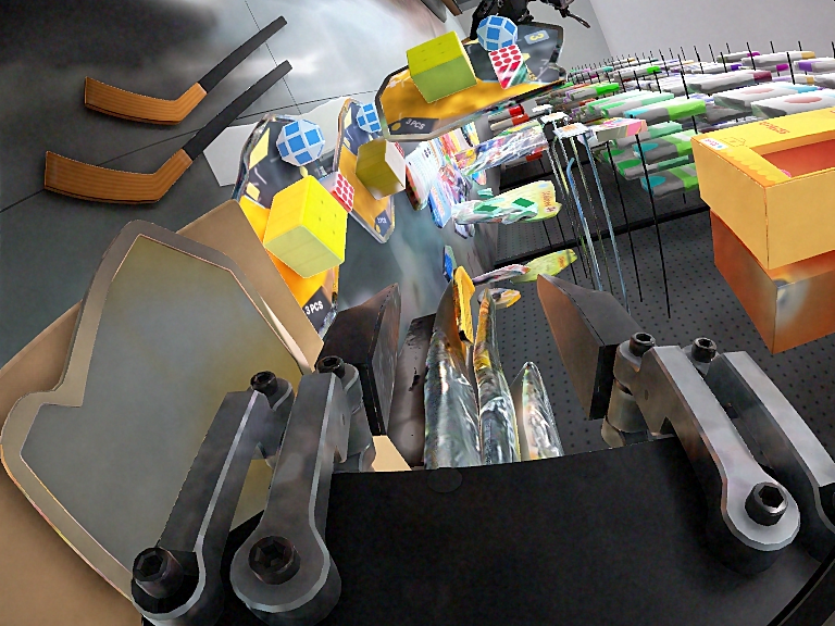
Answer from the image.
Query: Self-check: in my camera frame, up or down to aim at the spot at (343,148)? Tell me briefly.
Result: Up, in the camera frame.
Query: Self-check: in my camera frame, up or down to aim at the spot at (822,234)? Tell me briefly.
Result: Up, in the camera frame.
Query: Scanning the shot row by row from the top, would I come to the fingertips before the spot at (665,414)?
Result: Yes.
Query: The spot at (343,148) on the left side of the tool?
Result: Yes.
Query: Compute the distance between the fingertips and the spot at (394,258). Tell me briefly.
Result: Distance is 41.2 cm.
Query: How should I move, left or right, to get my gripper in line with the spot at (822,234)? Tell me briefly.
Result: I'm going with right.
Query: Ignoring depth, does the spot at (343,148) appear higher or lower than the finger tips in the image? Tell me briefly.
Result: In the image, the spot at (343,148) appears higher than the finger tips.
